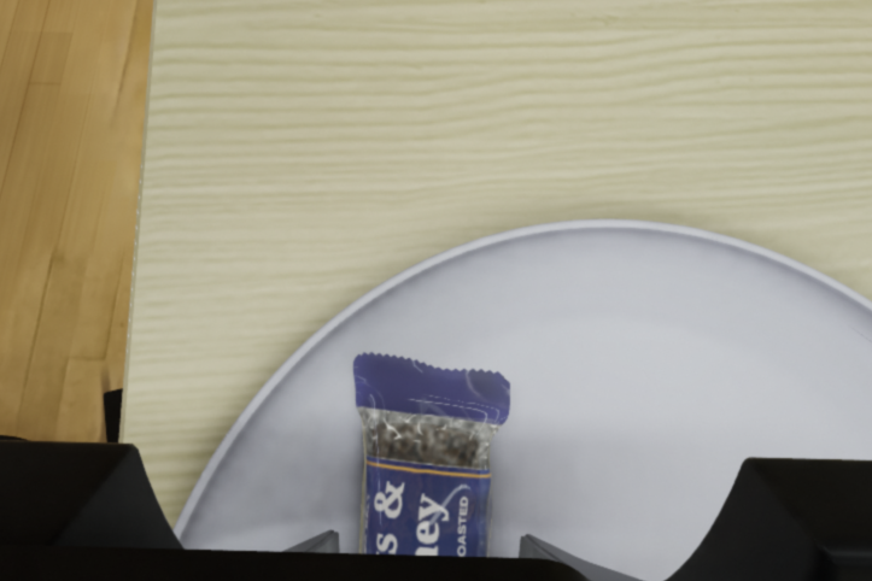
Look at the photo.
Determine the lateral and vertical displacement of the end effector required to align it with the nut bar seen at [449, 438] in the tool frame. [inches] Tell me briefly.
Move 0.2 inches right and 0.9 inches up.
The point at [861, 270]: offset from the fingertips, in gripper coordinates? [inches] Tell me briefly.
You'd move 5.8 inches right, 2.0 inches up and 2.5 inches forward.
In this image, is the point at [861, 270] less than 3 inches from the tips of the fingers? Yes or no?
No
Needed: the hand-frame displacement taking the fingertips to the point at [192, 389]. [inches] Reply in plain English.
3.0 inches left, 0.9 inches up and 1.4 inches forward to reach the point at [192, 389].
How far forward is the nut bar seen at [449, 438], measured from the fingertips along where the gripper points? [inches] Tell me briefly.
The nut bar seen at [449, 438]: 0.6 inches.
